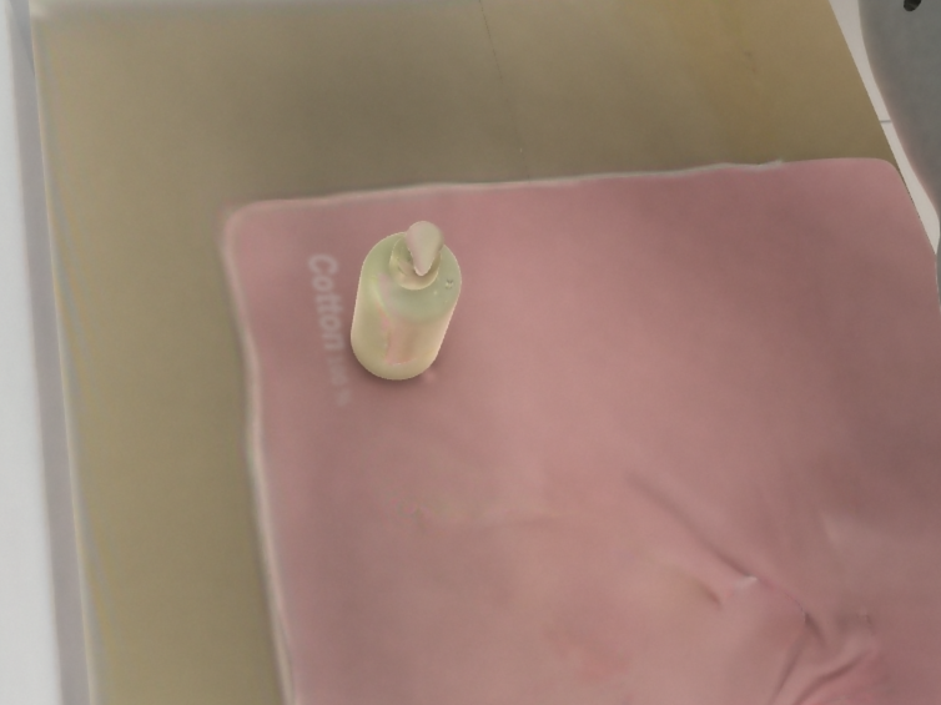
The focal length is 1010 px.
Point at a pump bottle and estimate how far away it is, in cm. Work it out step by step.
Position in the image: (403, 321)
Edge pixels: (357, 293), (449, 322)
Size in pixels = √((449 − 357)² + (322 − 293)²) = 96 px
Physical size ≈ 7.0 cm
Depth = focal length × physical size ÷ size in pixels = 1010 × 7.0 ÷ 96 = 73.6 cm
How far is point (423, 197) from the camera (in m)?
0.885
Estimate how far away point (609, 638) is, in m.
0.772
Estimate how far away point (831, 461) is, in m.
0.884
